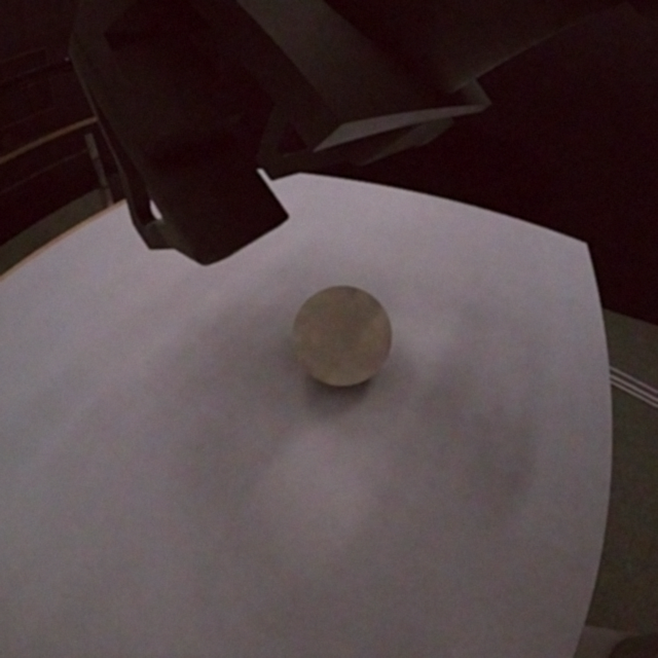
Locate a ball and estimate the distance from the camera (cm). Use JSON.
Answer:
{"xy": [360, 330], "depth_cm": 11.7}

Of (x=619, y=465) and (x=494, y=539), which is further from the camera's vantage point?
(x=619, y=465)

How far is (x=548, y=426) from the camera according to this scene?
0.119 m

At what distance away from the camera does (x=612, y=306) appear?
3.585ft

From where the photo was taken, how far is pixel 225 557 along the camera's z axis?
0.292 feet

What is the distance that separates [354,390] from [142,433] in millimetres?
93

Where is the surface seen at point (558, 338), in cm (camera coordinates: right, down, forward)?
(12.7, 0.5, 15.8)

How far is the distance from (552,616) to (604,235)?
1.409 meters

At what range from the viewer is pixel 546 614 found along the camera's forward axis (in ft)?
0.213

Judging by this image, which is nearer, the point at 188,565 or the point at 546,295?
the point at 188,565

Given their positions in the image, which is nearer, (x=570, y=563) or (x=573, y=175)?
(x=570, y=563)

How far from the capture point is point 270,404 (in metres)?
0.136

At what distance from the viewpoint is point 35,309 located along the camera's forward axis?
0.196m

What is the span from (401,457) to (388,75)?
11.5 cm

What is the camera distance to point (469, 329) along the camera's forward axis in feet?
0.544

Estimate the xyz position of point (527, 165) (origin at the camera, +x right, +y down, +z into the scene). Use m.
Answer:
(0.698, -0.576, 0.951)

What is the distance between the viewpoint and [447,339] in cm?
16.1

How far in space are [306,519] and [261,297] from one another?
0.126 m
